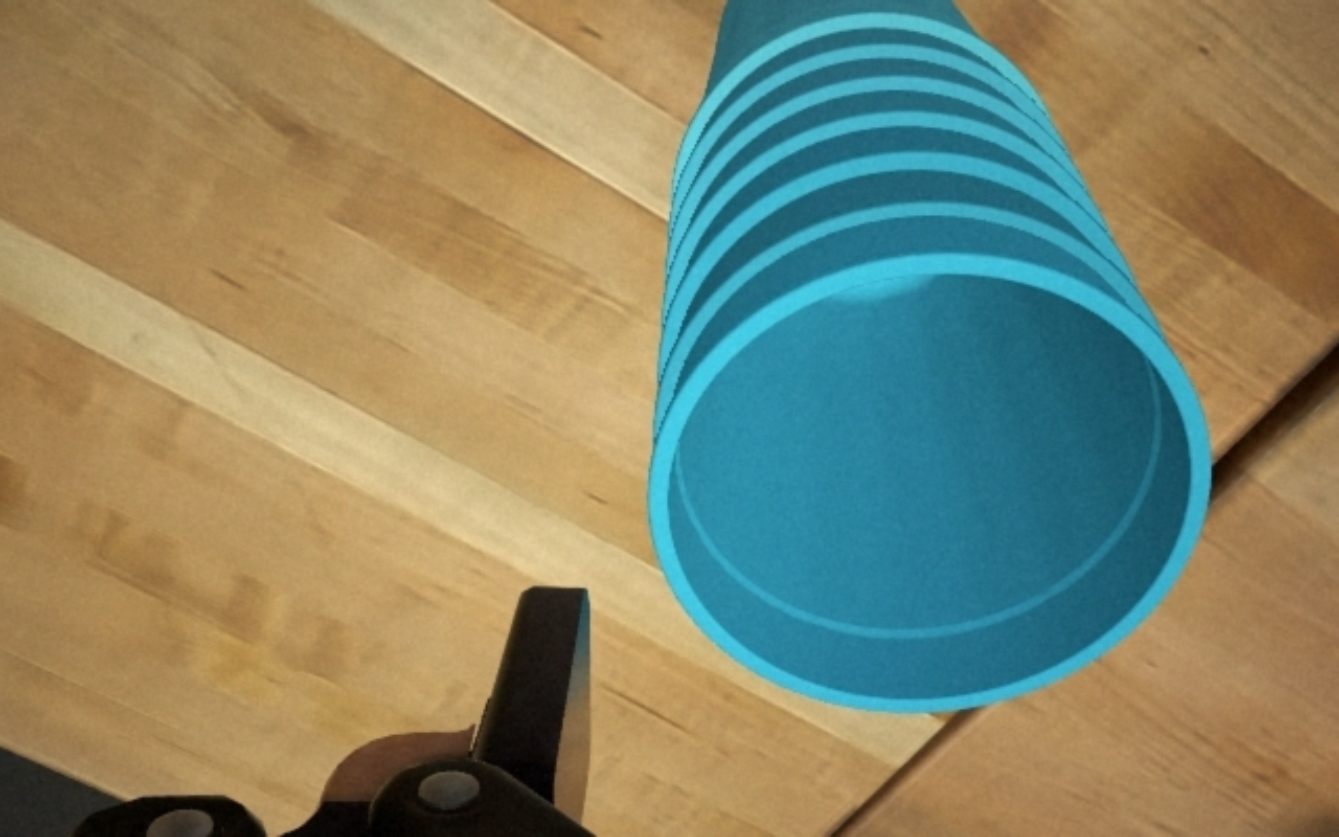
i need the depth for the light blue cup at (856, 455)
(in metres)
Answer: 0.268 metres
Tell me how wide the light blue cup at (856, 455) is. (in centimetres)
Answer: 7.6 centimetres
